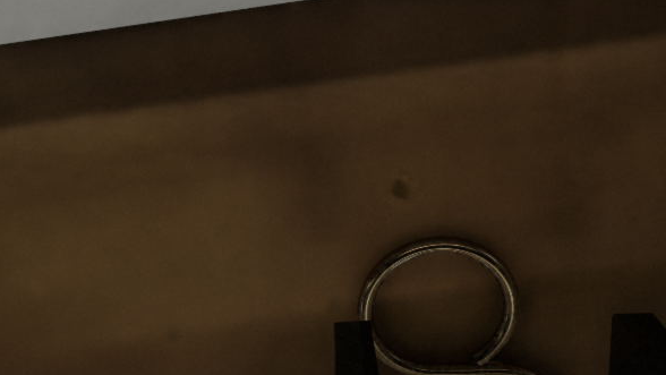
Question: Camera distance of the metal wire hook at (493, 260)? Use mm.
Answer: 188 mm

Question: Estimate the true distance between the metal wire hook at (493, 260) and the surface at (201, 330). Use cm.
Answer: 6.7 cm

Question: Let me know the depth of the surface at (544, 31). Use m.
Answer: 0.169 m

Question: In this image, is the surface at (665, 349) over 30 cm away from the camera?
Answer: No

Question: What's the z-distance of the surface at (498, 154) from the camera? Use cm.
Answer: 18.1 cm

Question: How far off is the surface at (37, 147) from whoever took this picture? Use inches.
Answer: 7.0 in

